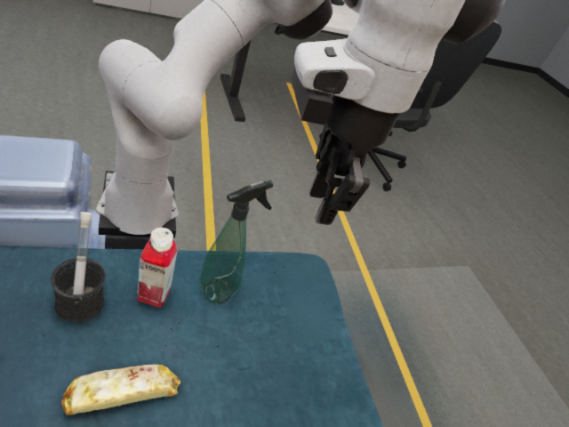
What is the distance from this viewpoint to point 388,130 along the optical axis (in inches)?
18.46

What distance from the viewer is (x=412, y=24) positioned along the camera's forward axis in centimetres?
38.1

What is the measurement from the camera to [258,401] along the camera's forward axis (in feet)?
2.669

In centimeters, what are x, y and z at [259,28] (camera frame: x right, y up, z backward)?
(-5.0, 36.4, -85.8)

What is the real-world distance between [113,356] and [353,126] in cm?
62.4

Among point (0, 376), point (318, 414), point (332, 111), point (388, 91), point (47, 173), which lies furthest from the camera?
point (47, 173)

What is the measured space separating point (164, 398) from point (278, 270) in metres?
0.400

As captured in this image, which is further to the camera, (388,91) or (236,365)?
(236,365)

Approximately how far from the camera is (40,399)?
71.4 cm

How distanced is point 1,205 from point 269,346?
701 mm

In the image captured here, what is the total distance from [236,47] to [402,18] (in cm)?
53.3

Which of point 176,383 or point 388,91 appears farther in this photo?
point 176,383

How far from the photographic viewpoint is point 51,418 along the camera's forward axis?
699 mm

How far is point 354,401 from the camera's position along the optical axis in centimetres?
86.8

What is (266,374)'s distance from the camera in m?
0.858

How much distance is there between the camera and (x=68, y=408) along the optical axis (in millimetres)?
691

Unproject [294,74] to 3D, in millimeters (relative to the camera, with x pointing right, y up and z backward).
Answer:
(11, 154, -483)
